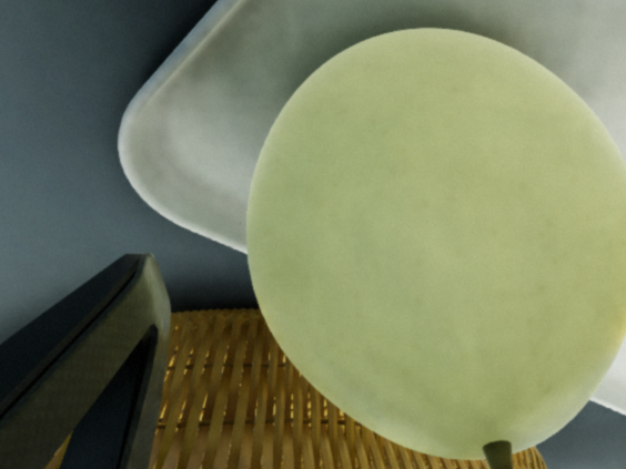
Input: Range to the pale pear at (412, 181) in meters? Roughly is fine.
Output: 0.08
Input: Is the gap between the camera and point (86, 190) smaller than 0.12 meters?
Output: No.
Input: Is point (594, 201) or is point (151, 115) the farther one from the camera?
Output: point (151, 115)
Input: Give the range difference of point (248, 360) relative to point (427, 62). Measure in meters. Roughly is fine.
Output: 0.11
Input: depth check: point (470, 240) beyond point (418, 465)?
Output: No.
